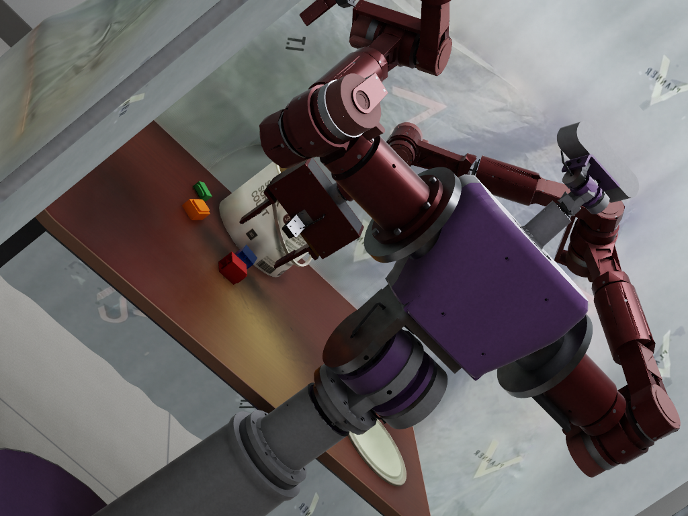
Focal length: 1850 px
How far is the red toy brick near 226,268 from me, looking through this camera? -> About 317 cm
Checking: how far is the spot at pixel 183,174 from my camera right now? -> About 332 cm
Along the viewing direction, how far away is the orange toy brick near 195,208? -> About 321 cm
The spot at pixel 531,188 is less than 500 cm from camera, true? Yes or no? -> Yes
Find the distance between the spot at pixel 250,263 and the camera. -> About 328 cm
